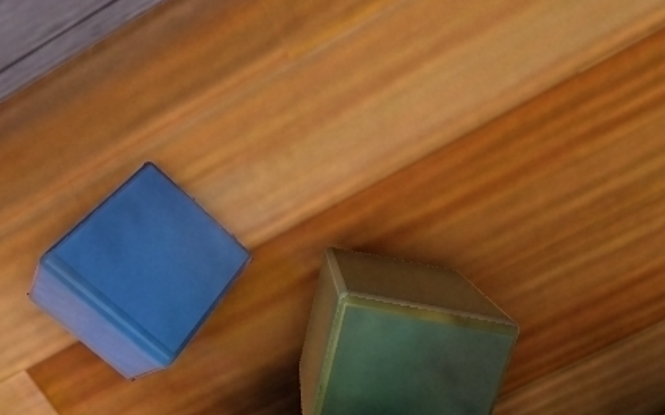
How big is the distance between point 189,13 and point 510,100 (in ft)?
0.214

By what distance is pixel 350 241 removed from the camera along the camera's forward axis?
0.343 ft

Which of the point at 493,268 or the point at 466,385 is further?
the point at 493,268

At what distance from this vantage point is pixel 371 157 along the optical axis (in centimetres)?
10.2

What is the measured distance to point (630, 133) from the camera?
0.349ft

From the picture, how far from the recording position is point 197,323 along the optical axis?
0.089 m

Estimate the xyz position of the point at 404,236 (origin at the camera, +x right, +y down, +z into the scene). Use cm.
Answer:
(1.5, 0.6, 10.6)

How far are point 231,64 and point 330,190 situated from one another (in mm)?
32

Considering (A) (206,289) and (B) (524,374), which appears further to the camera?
(B) (524,374)

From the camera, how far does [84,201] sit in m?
0.097

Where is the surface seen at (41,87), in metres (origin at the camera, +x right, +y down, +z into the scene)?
(-0.057, -0.024, 0.093)

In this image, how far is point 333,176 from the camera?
10.2 centimetres

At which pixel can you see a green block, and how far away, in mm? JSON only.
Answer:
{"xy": [417, 396], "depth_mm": 80}

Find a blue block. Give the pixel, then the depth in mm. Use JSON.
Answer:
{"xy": [154, 279], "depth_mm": 87}

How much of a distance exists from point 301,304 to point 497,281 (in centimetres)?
4.3

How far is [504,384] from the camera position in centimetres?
11.4

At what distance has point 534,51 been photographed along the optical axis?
10.1 centimetres

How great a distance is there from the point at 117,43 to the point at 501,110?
0.077m
